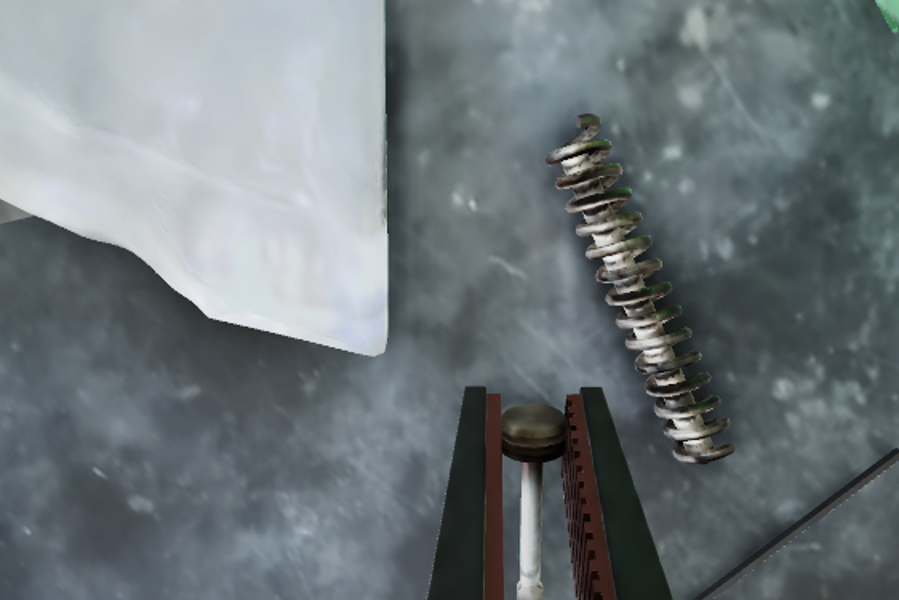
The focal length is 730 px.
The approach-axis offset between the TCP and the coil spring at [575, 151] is 2.3 inches.
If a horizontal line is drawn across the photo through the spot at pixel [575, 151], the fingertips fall below it.
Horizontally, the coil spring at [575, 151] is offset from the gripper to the right.
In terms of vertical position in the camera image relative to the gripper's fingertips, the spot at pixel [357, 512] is further down.
